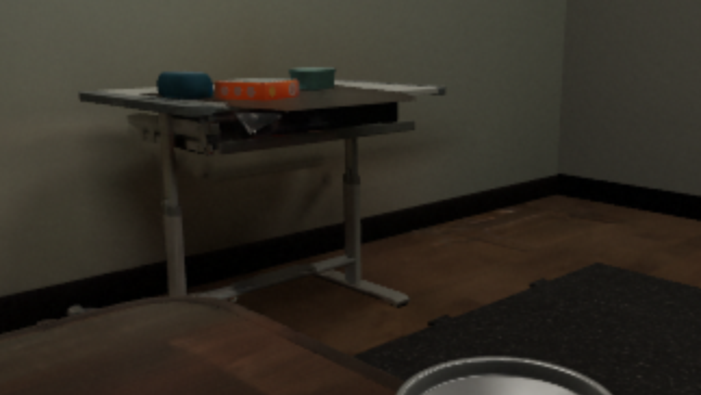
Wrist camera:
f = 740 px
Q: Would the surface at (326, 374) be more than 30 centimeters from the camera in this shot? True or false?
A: true
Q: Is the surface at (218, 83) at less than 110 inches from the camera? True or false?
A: true
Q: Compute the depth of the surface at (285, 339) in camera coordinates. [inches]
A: 16.1 inches
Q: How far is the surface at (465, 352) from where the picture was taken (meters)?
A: 2.015 meters
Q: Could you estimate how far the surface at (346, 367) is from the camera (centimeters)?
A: 37.1 centimeters
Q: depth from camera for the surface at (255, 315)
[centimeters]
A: 44.3 centimeters
